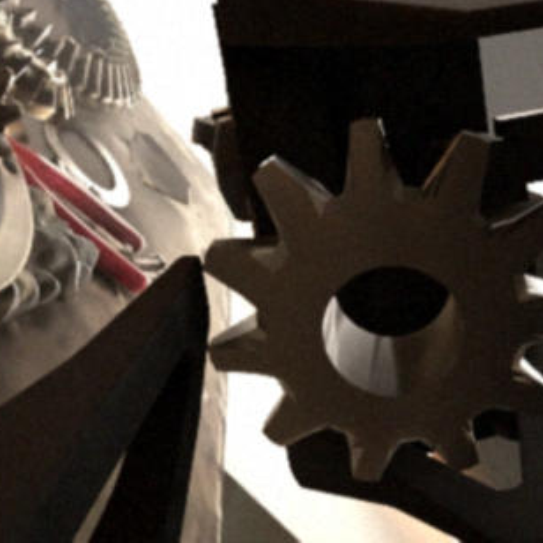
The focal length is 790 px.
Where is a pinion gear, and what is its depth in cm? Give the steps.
Position in the image: (388, 223)
Endpoints: (337, 429), (462, 130)
Apparent size = √((462 - 337)² + (429 - 130)²) = 324 px
True size ≈ 5.0 cm
Depth = focal length × true size / apparent size = 790 × 5.0 / 324 = 12.2 cm
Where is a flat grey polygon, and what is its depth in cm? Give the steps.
Position in the image: (178, 185)
Endpoints: (134, 138), (183, 204)
Apparent size = √((183 - 134)² + (204 - 138)²) = 82 px
True size ≈ 7.3 cm
Depth = focal length × true size / apparent size = 790 × 7.3 / 82 = 70.3 cm
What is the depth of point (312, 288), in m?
0.12
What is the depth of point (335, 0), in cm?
12.7
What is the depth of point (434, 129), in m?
0.20
